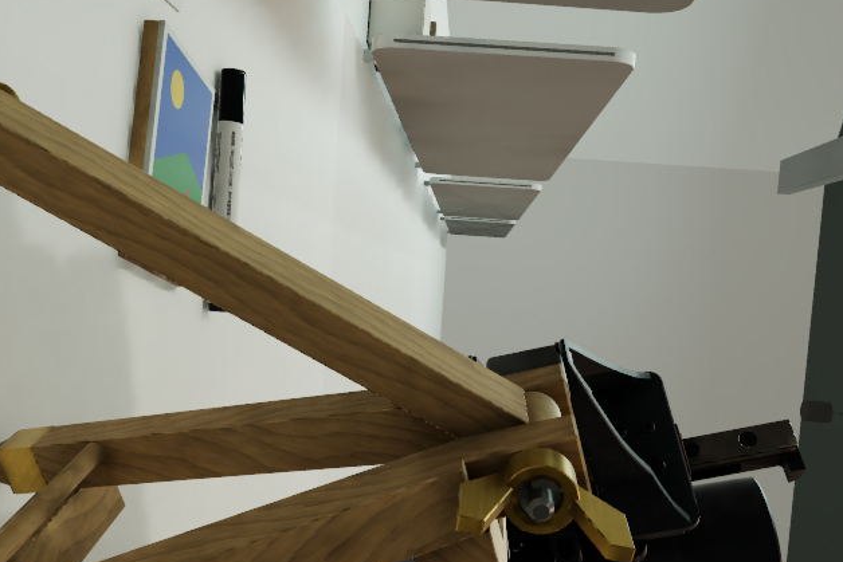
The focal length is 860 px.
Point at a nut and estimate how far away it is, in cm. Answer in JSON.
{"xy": [470, 517], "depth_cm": 16.2}
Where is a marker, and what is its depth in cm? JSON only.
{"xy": [230, 149], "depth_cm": 50.6}
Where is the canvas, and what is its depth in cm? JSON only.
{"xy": [179, 156], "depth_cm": 42.2}
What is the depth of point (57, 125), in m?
0.19
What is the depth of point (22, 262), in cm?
30.2
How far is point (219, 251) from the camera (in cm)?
18.2
